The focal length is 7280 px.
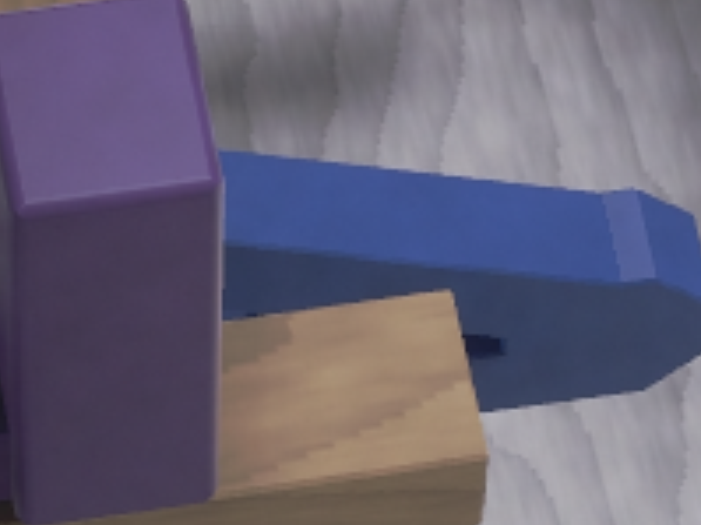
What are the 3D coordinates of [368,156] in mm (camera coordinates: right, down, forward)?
(2, -9, 641)

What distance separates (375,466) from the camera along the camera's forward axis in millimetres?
428

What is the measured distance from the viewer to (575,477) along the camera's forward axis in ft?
2.046

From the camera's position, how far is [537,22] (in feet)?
2.128

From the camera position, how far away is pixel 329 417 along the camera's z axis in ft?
1.410

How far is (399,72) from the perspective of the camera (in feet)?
2.118

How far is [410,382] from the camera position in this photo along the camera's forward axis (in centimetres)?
43.1

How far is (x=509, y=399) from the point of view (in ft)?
1.918

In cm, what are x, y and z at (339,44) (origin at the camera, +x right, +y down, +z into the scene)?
(-0.1, -1.9, 64.7)

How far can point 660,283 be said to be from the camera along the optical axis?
0.574 metres

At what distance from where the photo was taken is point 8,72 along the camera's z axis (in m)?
0.400
